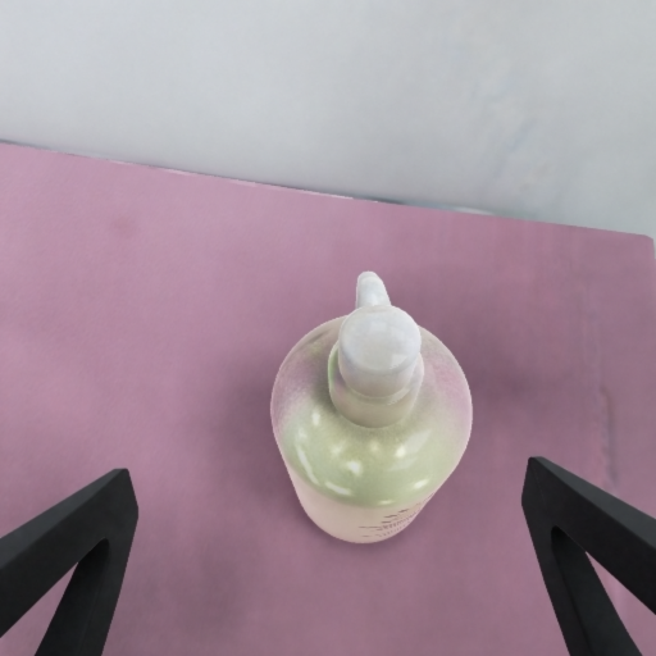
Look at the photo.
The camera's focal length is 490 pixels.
Input: Now find how far the pale yellow lotion bottle at <373, 428> is from the point at <522, 528>.
(1) 16.6 centimeters
(2) 11.0 centimeters
Output: (1)
Input: How much distance separates the camera from the point at <367, 431>?
(1) 33.9 centimeters
(2) 17.4 centimeters
(3) 9.0 centimeters
Output: (2)
Input: What distance is the pale yellow lotion bottle at <373, 428> from the camera at?
(1) 94.3 centimeters
(2) 17.5 centimeters
(3) 30.6 centimeters
(4) 53.8 centimeters
Output: (2)
Input: what is distance of the point at <306, 279> to the camera
(1) 15.2 centimeters
(2) 37.2 centimeters
(3) 23.8 centimeters
(4) 9.8 centimeters
Output: (2)
Input: Check if the point at <100, 140> is closer to camera than the point at <584, 31>.
(1) No
(2) Yes
Output: (1)
Input: Does the point at <318, 595> sit beyond the 21 centimeters mark from the camera?
(1) Yes
(2) No
Output: (1)
Input: What's the distance from my viewpoint to the point at <522, 528>?
(1) 93.5 centimeters
(2) 62.9 centimeters
(3) 28.4 centimeters
(4) 42.3 centimeters
Output: (3)
